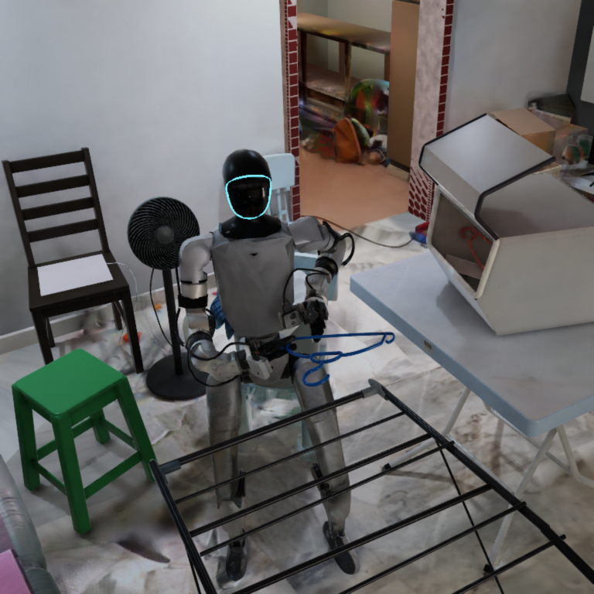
**Question:** What is the depth value of the blue hanger located at 308,371 (meters)? Leave out the unit.
**Answer:** 1.51

**Question:** Depth of the black drying rack located at 205,579 from the viewer (meters)? Leave out the unit.
**Answer:** 1.07

**Question:** Please report the distance between the lens and the point at 66,359. Use meters. Leave out the unit.
**Answer:** 2.33

**Question:** Can you measure the blue hanger located at 308,371 to the fan located at 151,215 (meters)? Leave out the unit.
**Answer:** 1.32

**Question:** Looking at this photo, what's the depth of the point at 462,132 (meters)? Leave out the unit.
**Answer:** 1.89

**Question:** Relative to the camera, is the dark wooden chair located at 52,296 nearer than the green stool located at 73,377? Yes or no?
**Answer:** no

**Question:** The point at 40,196 further away than the point at 256,578? Yes or no?
**Answer:** yes

